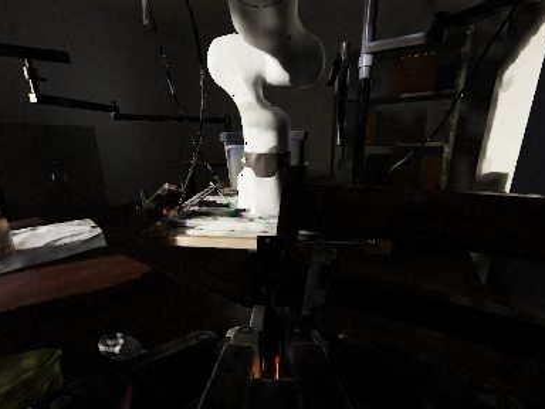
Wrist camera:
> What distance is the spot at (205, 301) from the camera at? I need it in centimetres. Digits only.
35.6
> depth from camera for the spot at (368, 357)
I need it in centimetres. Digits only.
8.9
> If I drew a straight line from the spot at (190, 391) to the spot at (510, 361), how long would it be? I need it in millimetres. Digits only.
1629
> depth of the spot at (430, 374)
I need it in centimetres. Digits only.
7.5
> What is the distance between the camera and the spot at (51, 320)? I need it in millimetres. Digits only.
319
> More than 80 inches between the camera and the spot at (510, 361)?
no
